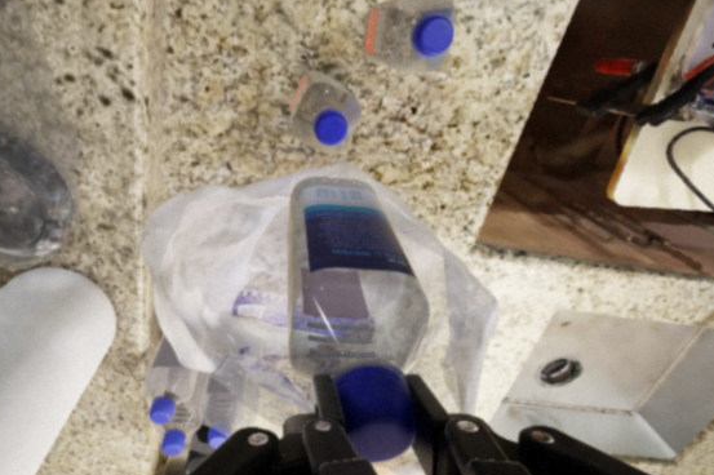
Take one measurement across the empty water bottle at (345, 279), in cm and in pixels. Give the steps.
Actual size: about 6.0 cm
Edge pixels: (288, 280), (418, 278)
Size in the image = sqrt((418 - 288)^2 + (280 - 278)^2) = 130 px
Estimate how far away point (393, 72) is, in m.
0.503
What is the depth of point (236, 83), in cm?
50.3
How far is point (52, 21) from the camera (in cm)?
36.7
